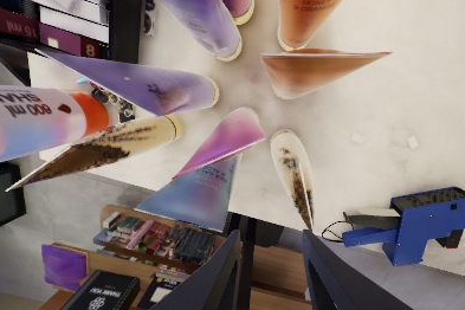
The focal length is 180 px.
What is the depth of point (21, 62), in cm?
51.6
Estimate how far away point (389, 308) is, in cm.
4.6
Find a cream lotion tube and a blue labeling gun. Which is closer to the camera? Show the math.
Cream lotion tube: at (292, 175), depth ≈ 14.7 cm
Blue labeling gun: at (447, 217), depth ≈ 30.5 cm
Comparison: 14.7 < 30.5
Closer: cream lotion tube
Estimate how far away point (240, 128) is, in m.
0.152
